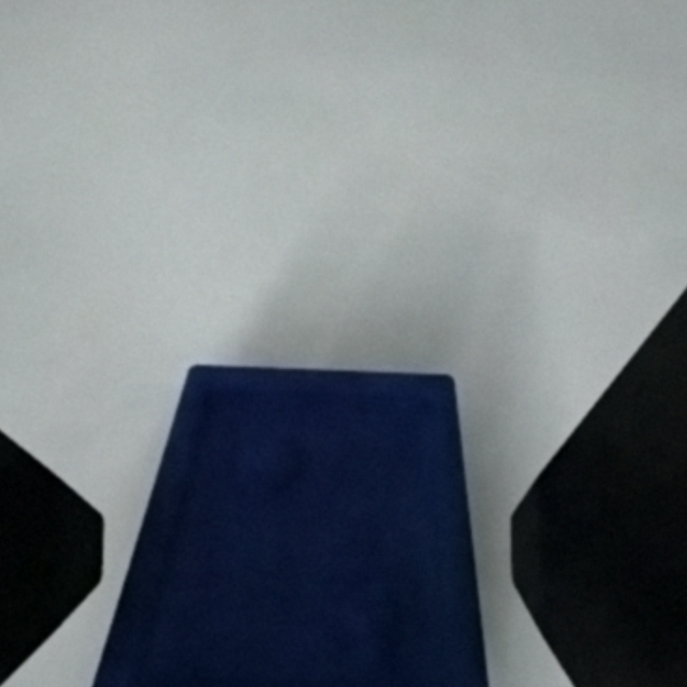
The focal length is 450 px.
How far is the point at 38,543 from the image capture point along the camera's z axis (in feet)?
0.241

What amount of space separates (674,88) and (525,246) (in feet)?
0.818

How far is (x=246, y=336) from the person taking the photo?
0.737 feet

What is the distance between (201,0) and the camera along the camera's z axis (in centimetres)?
44.7

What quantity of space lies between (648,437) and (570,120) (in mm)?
356

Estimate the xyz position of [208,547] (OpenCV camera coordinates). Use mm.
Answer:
(-21, 31, 78)

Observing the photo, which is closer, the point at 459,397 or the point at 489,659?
the point at 489,659

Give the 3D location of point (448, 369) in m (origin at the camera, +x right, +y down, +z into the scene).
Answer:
(0.049, 0.009, 0.213)

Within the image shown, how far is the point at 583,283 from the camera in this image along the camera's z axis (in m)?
0.236

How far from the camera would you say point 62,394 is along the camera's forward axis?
0.694 feet

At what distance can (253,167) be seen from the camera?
0.962 feet

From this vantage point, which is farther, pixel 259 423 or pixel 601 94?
pixel 601 94

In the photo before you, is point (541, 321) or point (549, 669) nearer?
point (549, 669)

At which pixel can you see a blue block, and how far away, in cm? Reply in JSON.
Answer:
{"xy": [364, 605], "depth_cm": 7.3}

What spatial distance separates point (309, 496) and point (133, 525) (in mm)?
131

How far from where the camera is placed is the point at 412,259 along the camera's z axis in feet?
0.813

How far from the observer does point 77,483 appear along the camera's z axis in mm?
192

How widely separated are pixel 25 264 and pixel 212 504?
0.239m
